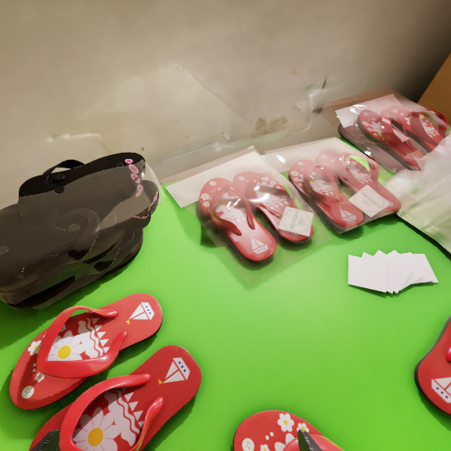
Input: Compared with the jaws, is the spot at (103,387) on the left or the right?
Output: left
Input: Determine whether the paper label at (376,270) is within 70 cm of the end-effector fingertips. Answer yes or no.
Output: yes
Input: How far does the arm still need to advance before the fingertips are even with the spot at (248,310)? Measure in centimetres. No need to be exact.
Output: around 25 cm
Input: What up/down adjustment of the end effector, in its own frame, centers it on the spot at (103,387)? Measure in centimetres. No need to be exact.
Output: down: 11 cm
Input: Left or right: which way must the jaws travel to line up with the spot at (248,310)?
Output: right
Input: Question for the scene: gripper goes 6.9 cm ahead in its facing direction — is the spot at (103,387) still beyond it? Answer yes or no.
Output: yes
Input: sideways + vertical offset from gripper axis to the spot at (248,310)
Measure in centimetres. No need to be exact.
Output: right: 7 cm / down: 8 cm
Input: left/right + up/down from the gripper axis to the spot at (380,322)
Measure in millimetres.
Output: right: 239 mm / down: 95 mm
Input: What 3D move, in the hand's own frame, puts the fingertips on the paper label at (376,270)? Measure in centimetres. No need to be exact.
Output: right: 26 cm / down: 4 cm / forward: 29 cm
